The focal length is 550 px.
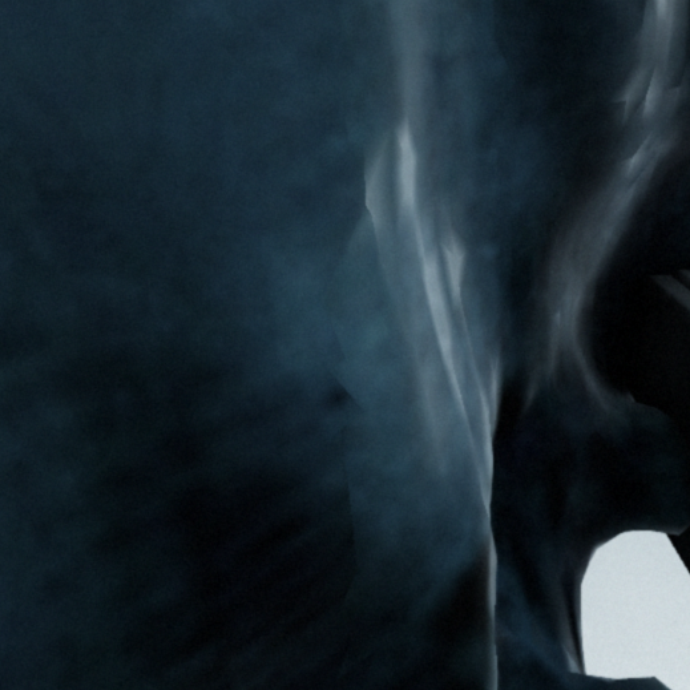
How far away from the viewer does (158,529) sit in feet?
0.07

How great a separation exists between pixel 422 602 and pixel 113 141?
0.03 metres

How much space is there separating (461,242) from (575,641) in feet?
0.12

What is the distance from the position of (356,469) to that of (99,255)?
0.01m

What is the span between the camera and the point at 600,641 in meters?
0.13

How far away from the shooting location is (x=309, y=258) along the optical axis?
2.0 centimetres

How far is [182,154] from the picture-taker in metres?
0.02

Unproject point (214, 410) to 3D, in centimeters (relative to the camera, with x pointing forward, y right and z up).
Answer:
(2.0, -0.5, -0.2)

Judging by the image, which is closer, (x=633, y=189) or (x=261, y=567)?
(x=261, y=567)

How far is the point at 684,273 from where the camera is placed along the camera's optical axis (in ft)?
0.21

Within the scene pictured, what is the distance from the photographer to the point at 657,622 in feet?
0.42

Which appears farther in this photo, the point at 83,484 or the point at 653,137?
the point at 653,137

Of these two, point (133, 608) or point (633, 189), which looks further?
point (633, 189)

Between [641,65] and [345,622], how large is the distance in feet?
0.14

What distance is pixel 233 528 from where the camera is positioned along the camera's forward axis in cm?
2.1

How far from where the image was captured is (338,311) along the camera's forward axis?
21mm

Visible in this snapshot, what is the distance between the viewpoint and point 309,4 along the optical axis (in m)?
0.02

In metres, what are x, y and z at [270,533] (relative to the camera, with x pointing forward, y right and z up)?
(0.022, -0.003, -0.007)

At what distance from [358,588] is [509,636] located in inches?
0.90

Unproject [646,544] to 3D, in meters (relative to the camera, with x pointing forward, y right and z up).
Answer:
(0.117, 0.064, -0.042)
